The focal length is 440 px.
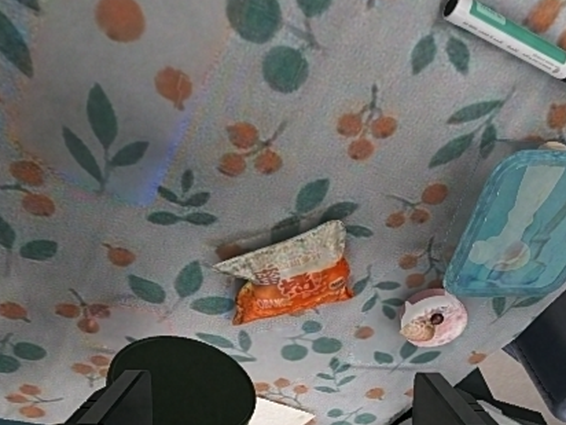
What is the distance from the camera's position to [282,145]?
0.351m

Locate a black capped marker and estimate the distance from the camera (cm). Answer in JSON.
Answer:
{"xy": [459, 8], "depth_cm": 29.3}

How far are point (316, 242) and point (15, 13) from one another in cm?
26.1

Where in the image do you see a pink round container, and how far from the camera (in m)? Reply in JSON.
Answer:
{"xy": [418, 315], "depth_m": 0.433}

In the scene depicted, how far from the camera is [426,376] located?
0.425ft

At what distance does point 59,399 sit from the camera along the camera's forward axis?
50.8cm

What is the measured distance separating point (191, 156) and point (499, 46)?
22.7 centimetres

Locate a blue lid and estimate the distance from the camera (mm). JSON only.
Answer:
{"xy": [510, 229], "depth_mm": 358}

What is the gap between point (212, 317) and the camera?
0.450m

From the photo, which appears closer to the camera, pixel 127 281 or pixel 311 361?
pixel 127 281

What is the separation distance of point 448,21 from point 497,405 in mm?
513

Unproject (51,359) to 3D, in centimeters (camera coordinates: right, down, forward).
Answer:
(-25.5, 16.4, 46.7)

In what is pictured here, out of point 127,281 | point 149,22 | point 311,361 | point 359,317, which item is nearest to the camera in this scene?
point 149,22

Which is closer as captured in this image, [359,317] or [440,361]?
[359,317]

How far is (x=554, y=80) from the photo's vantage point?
1.118 ft

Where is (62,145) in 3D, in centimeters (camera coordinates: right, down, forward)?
(-16.3, -4.7, 33.6)

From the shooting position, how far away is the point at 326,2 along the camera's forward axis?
30.0 centimetres

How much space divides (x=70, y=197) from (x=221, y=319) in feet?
0.619

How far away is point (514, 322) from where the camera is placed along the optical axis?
0.494 m

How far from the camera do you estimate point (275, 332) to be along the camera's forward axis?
18.54 inches

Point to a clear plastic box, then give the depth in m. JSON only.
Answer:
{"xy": [463, 212], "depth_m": 0.377}
